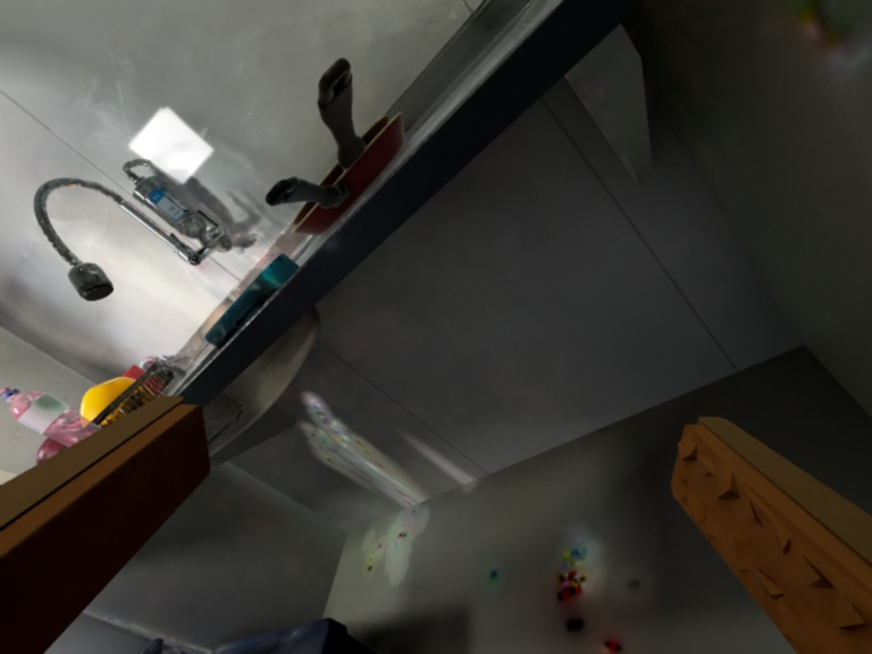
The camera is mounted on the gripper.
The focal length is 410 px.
> sideways and vertical correction to aim the gripper at the frying pan seen at [342, 93] (metres)?
0.106 m left and 0.149 m up, roughly.
> I need to center on the spot at [781, 48]. Shift left or right?
Right.
> In the hand cam, gripper up or down to aim squarely at the spot at [550, 14]?
Nudge it up.
> What do the fingertips have to move, sideways, up/down and forward/back, to reach the spot at [789, 64] (metres)?
Looks like 0.191 m right, 0.115 m up and 0.211 m forward.
> Which direction, left or right, aligns the end effector with the spot at [550, 14]?
Right for the spot at [550, 14].
> Q: Based on the wrist camera image, which vertical direction must the end effector shift to point directly at the spot at [781, 48]?
The gripper should go up.
